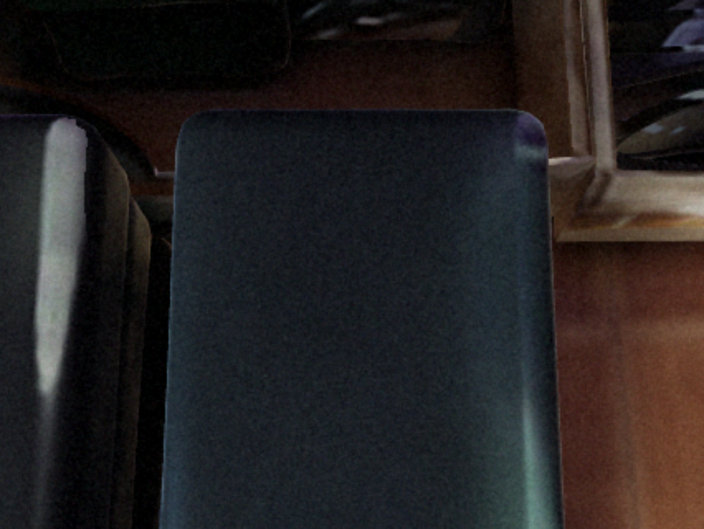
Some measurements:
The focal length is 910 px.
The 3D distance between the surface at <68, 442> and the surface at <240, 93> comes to 0.163 m.
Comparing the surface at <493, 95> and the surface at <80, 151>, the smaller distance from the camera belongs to the surface at <80, 151>.
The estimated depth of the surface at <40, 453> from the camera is 0.159 m.
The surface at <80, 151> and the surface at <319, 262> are 0.051 m apart.
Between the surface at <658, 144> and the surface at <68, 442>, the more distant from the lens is the surface at <658, 144>.
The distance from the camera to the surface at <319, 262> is 0.168 m.
